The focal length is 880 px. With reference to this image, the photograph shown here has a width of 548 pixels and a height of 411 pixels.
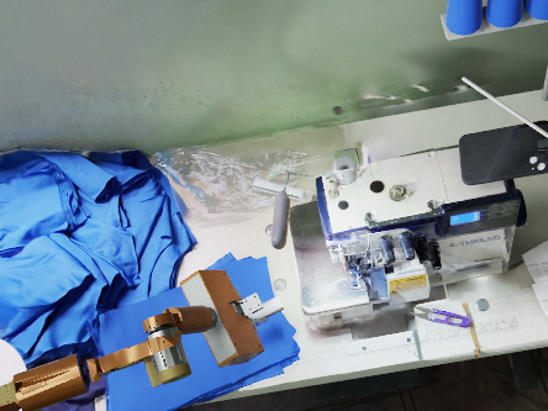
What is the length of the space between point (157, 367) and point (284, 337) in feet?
1.35

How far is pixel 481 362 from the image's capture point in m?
2.37

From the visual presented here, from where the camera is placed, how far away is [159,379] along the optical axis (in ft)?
4.18

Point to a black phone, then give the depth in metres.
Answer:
(523, 154), 1.413 metres

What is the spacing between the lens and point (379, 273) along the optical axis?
156.9 cm

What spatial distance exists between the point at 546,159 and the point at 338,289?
42.1 centimetres

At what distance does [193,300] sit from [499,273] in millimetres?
591

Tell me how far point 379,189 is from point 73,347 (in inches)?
24.99

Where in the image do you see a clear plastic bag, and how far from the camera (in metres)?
(199,189), 1.816 metres

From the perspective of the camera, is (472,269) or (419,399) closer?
(472,269)

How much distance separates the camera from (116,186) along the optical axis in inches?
71.62

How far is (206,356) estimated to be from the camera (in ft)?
5.36

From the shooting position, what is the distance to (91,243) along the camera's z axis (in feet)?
5.77

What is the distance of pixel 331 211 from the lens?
1478 millimetres

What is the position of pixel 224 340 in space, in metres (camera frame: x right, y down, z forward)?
(-0.079, 0.214, 1.402)

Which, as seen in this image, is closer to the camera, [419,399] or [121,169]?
[121,169]

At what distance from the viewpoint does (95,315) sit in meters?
1.64

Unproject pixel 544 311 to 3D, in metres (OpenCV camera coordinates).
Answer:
(0.490, 0.192, 1.592)

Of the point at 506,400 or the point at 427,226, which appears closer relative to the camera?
the point at 427,226
